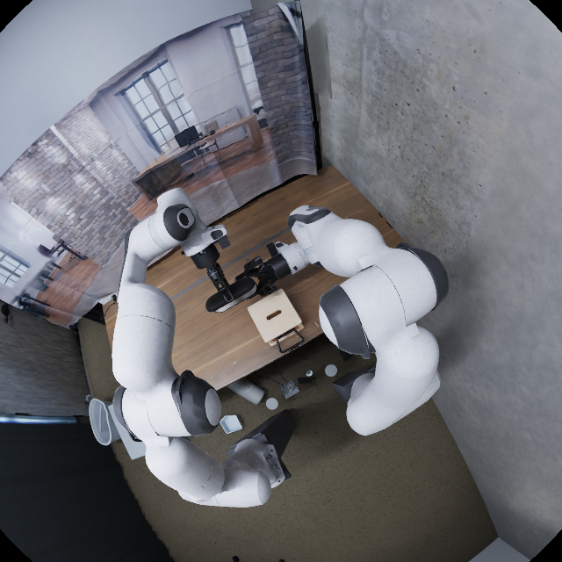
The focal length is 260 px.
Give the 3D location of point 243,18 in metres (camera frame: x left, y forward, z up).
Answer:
(0.109, 0.468, 0.767)

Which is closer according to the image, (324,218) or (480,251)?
(324,218)

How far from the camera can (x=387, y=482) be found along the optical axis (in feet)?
4.385

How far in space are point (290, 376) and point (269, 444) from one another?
93.6cm

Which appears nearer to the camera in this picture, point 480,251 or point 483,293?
point 480,251

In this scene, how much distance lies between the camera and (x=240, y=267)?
113.3 centimetres

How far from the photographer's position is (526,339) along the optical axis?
0.555 metres

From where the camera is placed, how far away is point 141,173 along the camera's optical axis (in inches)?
30.09

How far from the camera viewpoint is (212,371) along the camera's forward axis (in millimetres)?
977

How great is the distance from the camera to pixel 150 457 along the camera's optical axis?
334 millimetres

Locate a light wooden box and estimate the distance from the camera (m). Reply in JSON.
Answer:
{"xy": [257, 310], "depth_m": 0.931}

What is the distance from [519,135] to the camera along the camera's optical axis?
1.091ft

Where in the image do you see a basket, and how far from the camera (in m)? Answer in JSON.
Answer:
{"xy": [104, 432], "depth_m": 1.522}

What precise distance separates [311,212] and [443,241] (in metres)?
0.579

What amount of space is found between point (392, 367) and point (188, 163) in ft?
2.977

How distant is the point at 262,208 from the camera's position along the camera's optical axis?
1238 mm

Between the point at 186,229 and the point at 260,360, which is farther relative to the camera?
the point at 260,360

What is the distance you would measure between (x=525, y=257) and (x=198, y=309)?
47.48 inches

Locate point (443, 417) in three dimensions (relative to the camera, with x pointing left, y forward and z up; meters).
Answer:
(-1.172, 1.421, -0.983)

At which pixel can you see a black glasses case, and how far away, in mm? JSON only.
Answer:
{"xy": [248, 284], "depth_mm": 724}
